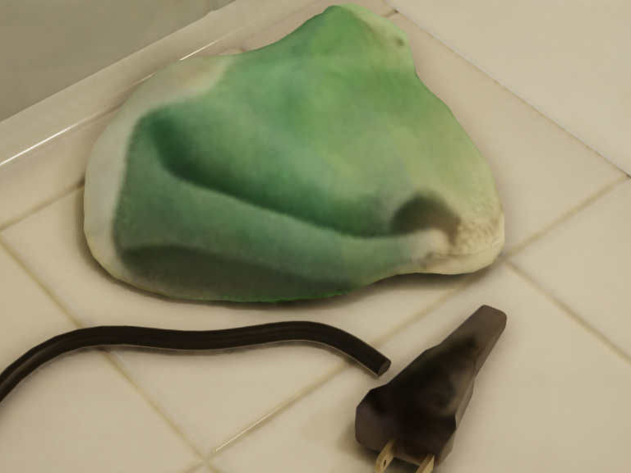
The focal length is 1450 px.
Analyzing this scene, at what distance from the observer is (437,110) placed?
18.08 inches

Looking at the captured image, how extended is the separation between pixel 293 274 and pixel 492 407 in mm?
70

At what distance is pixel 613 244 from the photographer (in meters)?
0.441

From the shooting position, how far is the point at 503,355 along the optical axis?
412mm

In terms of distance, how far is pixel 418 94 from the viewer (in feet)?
1.522

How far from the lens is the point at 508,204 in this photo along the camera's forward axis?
1.486ft

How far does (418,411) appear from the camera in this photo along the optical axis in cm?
38.1

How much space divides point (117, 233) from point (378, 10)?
5.66 inches

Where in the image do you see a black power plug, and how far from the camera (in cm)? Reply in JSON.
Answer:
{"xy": [404, 412], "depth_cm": 38.0}

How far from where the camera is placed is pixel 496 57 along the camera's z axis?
500 mm

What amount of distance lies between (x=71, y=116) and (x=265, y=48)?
0.068 metres

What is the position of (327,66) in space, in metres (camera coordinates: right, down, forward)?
(0.004, -0.054, 0.464)

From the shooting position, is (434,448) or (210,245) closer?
(434,448)

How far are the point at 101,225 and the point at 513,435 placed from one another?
13.7 centimetres

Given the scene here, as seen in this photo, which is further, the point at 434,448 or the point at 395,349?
the point at 395,349

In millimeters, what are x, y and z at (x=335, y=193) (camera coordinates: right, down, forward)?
(6, -13, 429)

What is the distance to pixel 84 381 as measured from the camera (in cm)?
41.0
